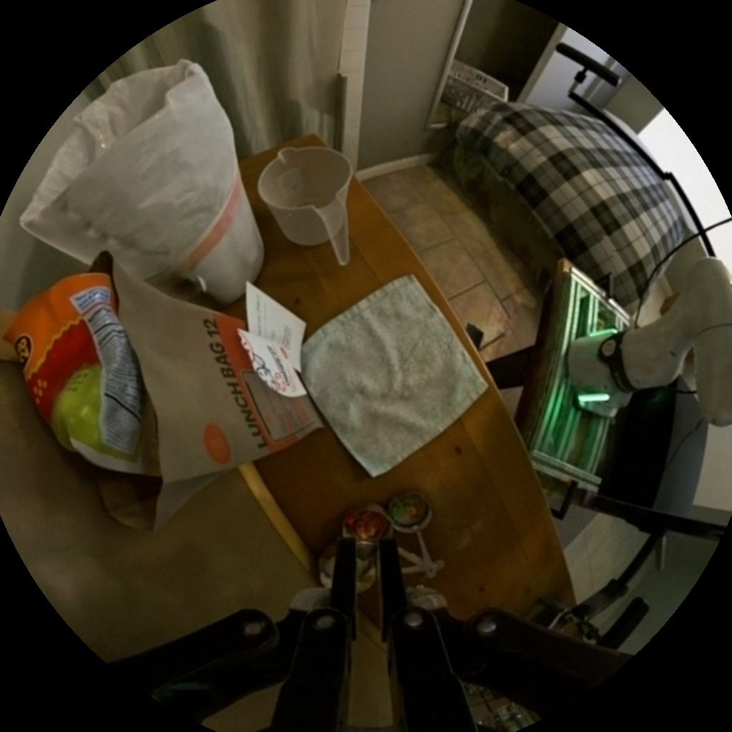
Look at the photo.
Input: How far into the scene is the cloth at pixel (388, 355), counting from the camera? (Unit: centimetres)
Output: 38.9
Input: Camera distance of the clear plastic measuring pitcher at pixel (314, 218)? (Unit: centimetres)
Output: 32.4
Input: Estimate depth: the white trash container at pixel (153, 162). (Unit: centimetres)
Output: 10.2
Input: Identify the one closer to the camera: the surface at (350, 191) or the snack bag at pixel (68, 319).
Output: snack bag at pixel (68, 319)
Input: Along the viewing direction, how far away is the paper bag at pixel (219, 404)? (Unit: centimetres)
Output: 16.5
